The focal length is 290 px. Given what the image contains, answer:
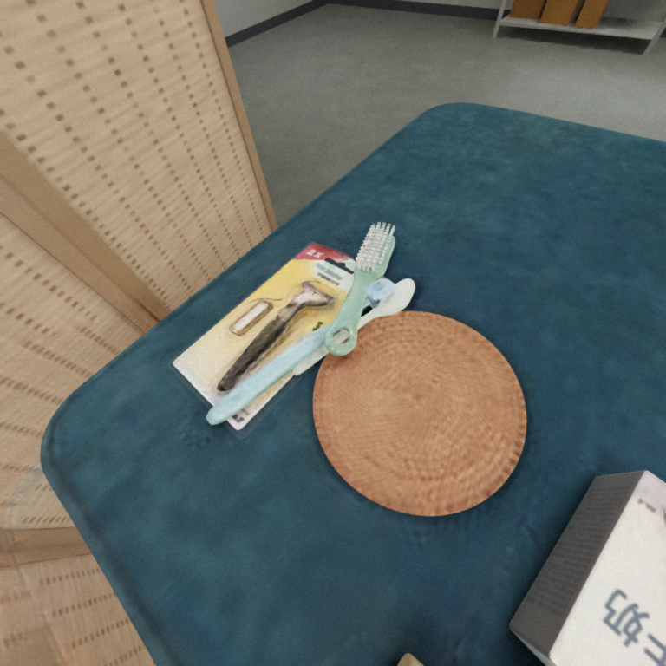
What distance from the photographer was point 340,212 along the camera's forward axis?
350 mm

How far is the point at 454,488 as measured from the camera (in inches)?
7.40

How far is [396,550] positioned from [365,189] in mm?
368

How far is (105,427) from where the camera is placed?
0.23m

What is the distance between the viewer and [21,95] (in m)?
0.38

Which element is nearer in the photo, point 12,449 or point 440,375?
point 440,375

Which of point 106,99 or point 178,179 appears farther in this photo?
point 178,179

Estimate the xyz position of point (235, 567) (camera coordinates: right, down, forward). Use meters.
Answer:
(-0.060, 0.144, 0.179)

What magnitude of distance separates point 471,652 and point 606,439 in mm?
157

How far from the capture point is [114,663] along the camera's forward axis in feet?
1.96

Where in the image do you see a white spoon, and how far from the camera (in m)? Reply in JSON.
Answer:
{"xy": [396, 304], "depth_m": 0.269}

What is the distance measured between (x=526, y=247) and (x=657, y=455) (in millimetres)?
200

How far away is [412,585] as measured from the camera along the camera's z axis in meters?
0.17

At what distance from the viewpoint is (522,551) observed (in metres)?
0.17

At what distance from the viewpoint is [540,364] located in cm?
23.2

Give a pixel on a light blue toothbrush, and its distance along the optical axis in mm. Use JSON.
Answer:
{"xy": [247, 394], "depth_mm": 218}

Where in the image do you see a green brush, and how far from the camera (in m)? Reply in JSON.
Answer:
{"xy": [355, 301], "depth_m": 0.254}

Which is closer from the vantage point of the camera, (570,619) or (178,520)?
(570,619)

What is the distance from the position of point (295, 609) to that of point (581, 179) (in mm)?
502

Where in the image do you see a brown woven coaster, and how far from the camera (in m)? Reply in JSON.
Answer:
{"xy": [432, 390], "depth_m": 0.223}

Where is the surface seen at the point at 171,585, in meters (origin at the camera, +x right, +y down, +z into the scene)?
(-0.098, 0.153, 0.177)
